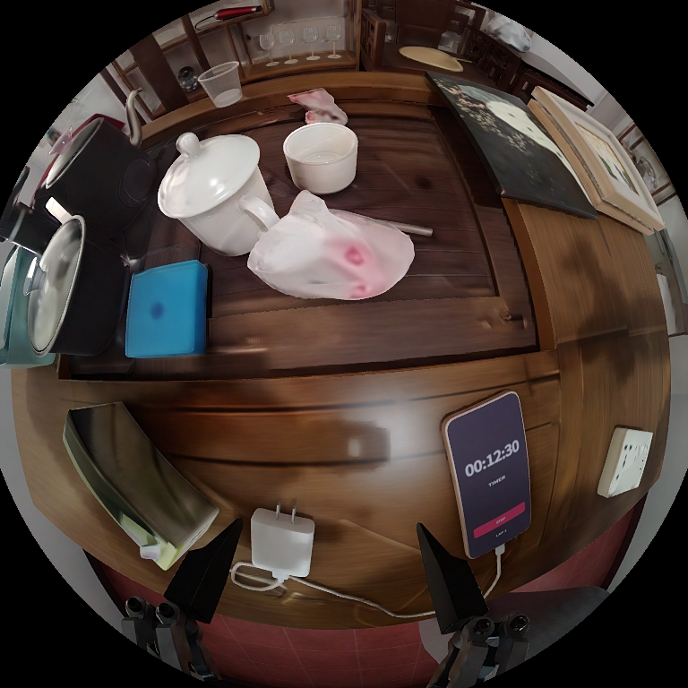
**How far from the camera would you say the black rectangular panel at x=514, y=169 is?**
19.1 centimetres from the camera.

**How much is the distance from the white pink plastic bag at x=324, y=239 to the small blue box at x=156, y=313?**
Roughly 17.7 centimetres.

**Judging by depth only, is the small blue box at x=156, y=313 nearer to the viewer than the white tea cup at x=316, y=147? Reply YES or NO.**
YES

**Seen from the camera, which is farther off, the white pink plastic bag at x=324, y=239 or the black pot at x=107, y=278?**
The black pot lies farther out.

